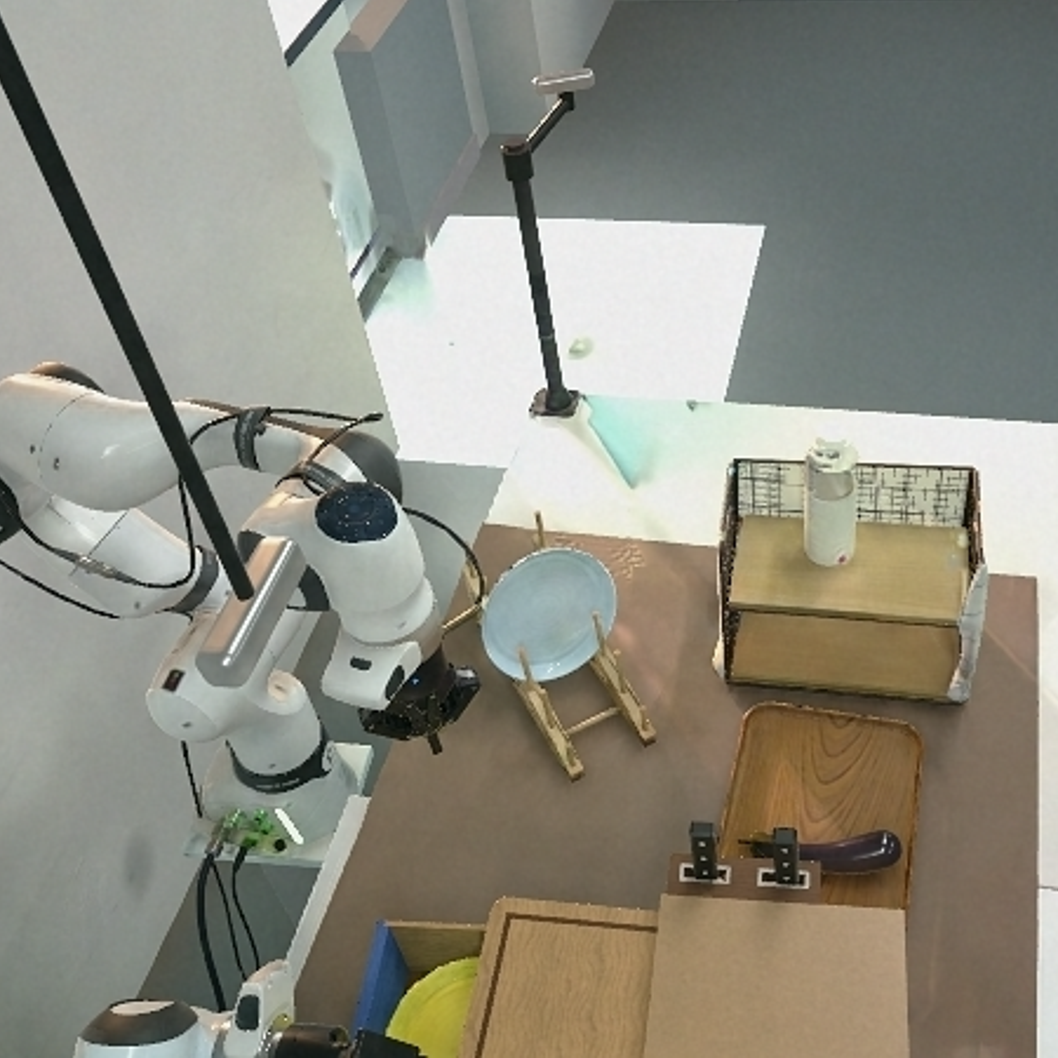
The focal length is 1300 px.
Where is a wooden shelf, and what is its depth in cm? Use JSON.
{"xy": [788, 621], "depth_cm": 174.2}
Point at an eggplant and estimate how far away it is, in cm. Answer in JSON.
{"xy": [887, 845], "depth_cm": 145.9}
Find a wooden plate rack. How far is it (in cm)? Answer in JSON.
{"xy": [539, 706], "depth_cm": 165.5}
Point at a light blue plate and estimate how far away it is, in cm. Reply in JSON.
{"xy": [537, 619], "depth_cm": 165.7}
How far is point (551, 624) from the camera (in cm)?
166.9
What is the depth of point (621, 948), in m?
1.223
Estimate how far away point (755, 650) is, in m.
1.712
